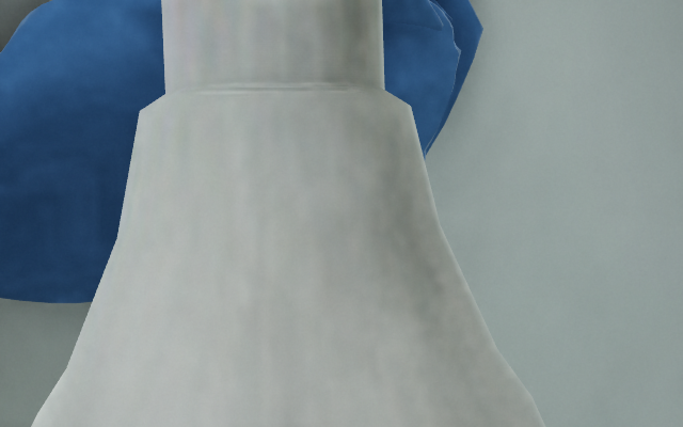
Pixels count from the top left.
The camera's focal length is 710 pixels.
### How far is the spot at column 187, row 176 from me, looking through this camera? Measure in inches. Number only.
2.7

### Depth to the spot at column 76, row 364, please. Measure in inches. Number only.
2.9

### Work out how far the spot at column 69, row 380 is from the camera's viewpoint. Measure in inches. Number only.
2.9

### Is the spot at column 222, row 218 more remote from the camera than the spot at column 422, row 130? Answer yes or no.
No.

